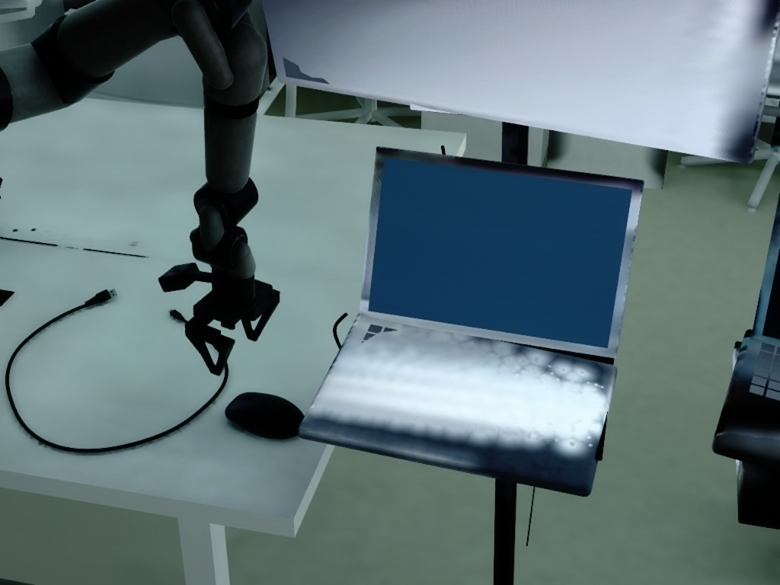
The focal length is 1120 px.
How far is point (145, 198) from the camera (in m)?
2.191
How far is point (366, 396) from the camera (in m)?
1.417
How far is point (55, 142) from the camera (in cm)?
241.7
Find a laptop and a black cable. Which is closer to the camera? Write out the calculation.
Laptop: pixel (442, 275), depth ≈ 150.5 cm
Black cable: pixel (100, 299), depth ≈ 185.7 cm
Comparison: 150.5 < 185.7
Closer: laptop
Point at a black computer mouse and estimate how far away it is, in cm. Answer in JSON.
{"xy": [247, 406], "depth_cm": 158.4}
